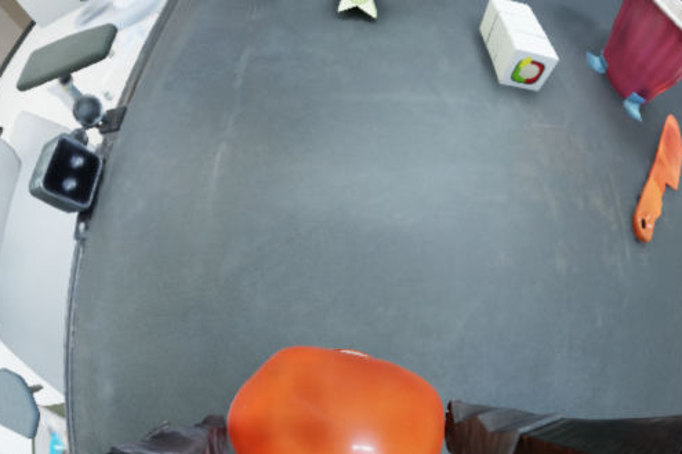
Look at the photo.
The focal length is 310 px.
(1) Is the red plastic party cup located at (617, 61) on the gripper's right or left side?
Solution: right
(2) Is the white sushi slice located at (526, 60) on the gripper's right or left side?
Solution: right
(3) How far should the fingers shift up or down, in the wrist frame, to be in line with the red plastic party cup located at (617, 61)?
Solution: up: 18.6 cm
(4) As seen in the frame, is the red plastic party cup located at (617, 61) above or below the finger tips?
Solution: above
